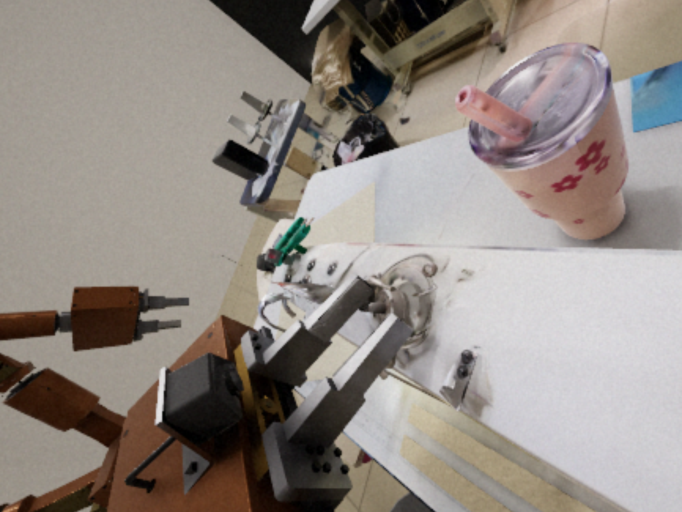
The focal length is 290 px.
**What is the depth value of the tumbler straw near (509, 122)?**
168 millimetres

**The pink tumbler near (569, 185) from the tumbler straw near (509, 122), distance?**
67 millimetres

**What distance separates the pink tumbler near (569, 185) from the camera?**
180 millimetres

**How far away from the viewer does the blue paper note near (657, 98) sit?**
249 millimetres

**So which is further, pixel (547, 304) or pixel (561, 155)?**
pixel (561, 155)

